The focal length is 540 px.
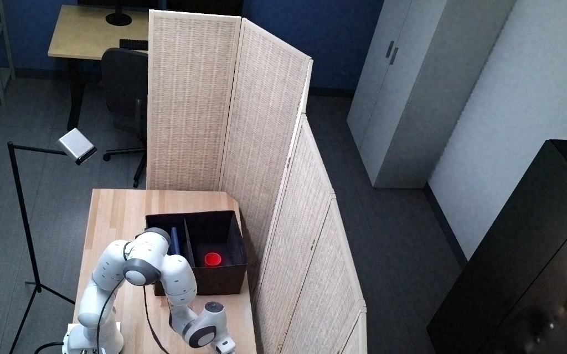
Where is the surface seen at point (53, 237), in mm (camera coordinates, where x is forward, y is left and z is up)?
(3524, 1494, -391)

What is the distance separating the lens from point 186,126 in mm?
2685

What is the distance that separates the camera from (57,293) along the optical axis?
2.96 metres

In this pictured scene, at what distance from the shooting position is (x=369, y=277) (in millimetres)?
3748

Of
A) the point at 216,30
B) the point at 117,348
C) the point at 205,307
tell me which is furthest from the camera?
the point at 216,30

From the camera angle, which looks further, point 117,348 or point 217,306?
point 117,348

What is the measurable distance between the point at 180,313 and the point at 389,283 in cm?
206.5

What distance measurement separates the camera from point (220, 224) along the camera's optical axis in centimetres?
262.6

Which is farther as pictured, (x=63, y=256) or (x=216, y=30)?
(x=63, y=256)

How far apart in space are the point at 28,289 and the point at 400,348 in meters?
2.28

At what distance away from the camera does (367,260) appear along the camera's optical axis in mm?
3860

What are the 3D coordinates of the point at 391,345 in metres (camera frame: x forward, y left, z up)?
(3.373, -0.671, -1.051)

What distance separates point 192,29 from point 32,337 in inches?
76.39

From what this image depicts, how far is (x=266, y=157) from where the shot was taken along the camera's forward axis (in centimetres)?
262.9

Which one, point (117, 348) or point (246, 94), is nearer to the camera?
point (117, 348)

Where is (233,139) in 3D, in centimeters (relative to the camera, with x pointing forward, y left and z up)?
(274.3, 25.4, 19.2)

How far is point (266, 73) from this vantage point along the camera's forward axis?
94.00 inches

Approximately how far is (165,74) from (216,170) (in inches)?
26.02

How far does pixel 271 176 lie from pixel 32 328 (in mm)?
1638

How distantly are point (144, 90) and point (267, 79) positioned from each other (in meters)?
1.36

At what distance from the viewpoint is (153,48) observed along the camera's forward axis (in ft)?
7.74

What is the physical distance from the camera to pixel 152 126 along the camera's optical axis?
2.65 metres

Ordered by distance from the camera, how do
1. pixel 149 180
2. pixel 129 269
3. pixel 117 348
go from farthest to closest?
pixel 149 180, pixel 117 348, pixel 129 269
